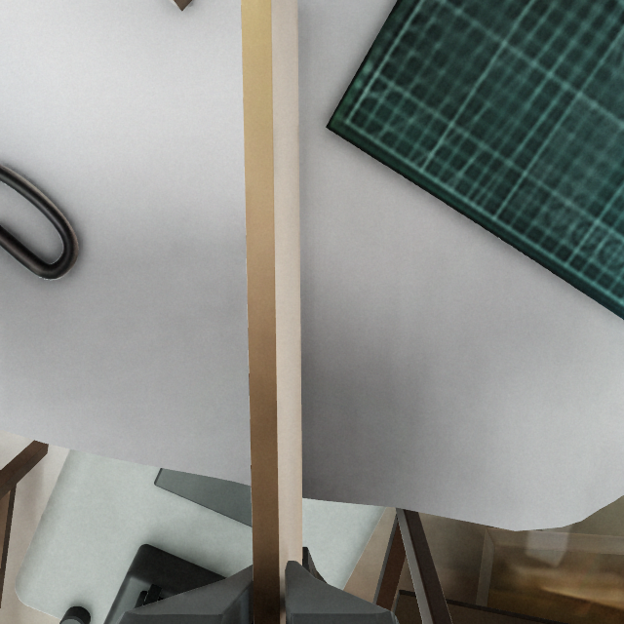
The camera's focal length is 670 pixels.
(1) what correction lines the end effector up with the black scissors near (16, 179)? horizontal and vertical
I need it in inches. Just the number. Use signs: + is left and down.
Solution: 6.2, -4.9
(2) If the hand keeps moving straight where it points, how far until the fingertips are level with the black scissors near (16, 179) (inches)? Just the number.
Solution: 8.0
